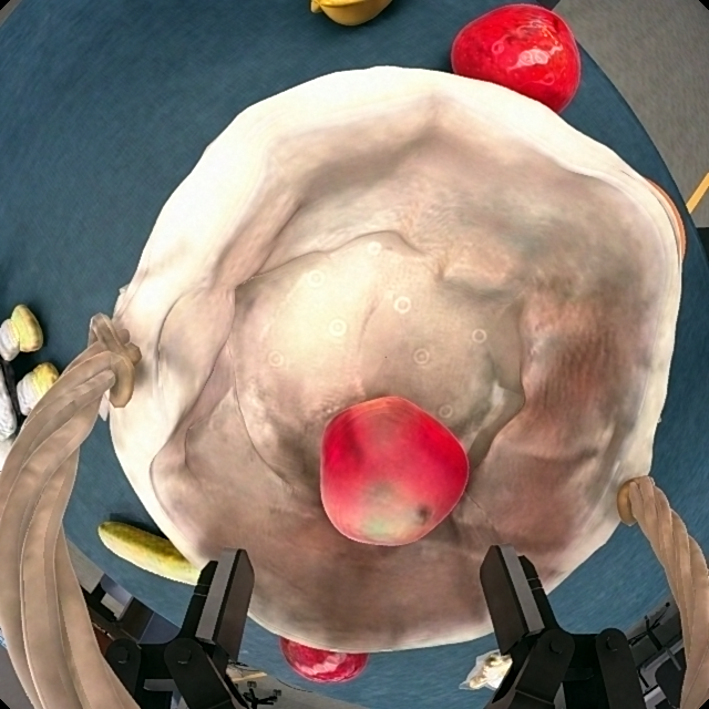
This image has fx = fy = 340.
Check whether the pinkish-red fruit located at (x=406, y=450) lies right of the TCP. Reply YES or NO.
YES

Figure out whether the surface at (x=514, y=55) lies left or right of the hand.
right

From the jaws, how far left or right is the surface at (x=553, y=430)? I need it in centimeters. No need to be exact.
9 centimeters right

The surface at (x=111, y=458) within 47 centimeters of the fingers' ends? Reply YES or NO.
YES

